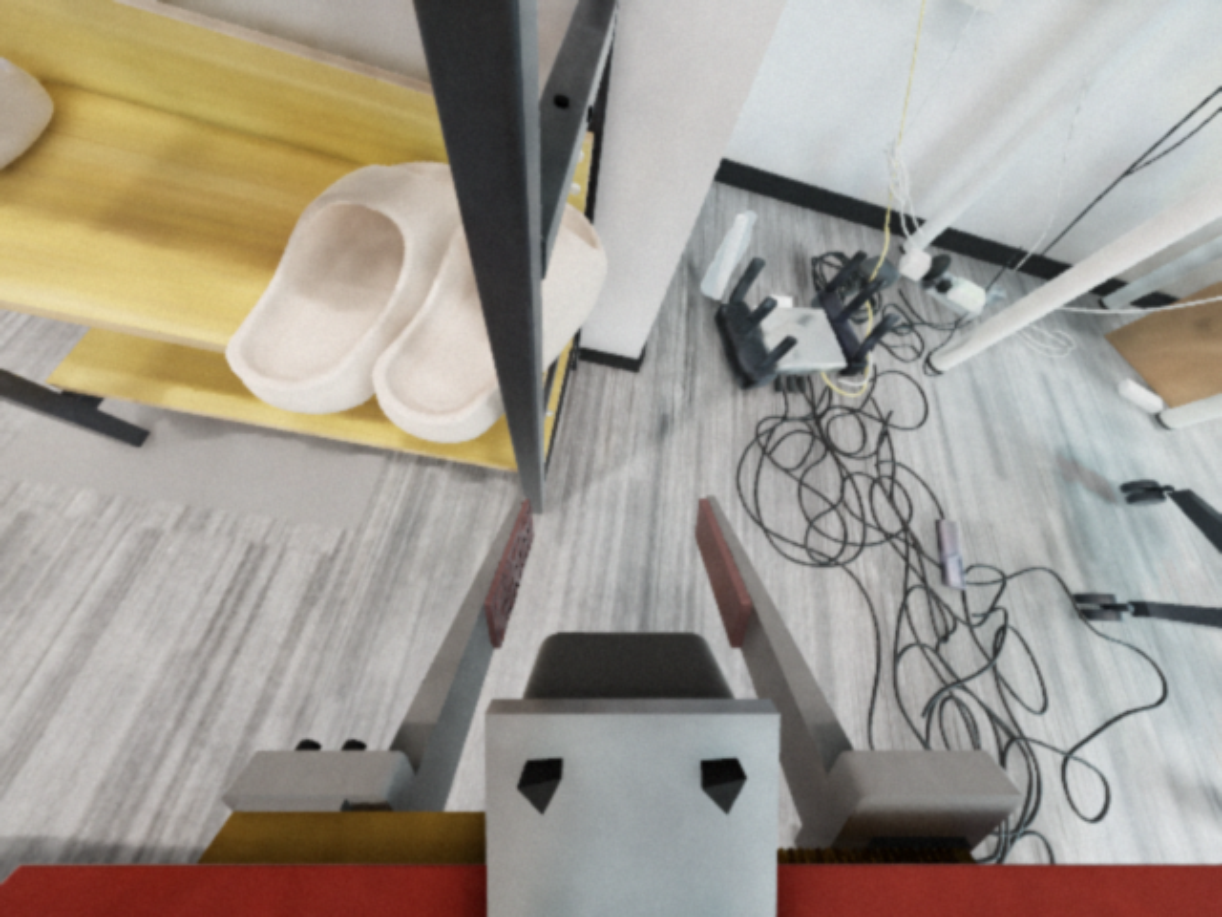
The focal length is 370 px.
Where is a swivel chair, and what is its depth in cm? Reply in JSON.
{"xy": [1116, 608], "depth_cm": 66.9}
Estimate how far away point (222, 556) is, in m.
0.495
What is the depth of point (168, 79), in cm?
32.8
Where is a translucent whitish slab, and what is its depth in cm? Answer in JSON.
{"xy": [732, 253], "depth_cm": 72.7}
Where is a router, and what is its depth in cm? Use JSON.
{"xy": [818, 337], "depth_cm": 78.8}
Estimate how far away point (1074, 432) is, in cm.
90.1
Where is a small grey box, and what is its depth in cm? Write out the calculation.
Pixel: (955, 564)
Opposite edges: (945, 519), (955, 589)
Size in the image = √((955 − 945)² + (589 − 519)²) = 71 px
True size ≈ 13.0 cm
Distance from the camera = focal length × true size / size in the image = 370 × 13.0 / 71 = 67.7 cm
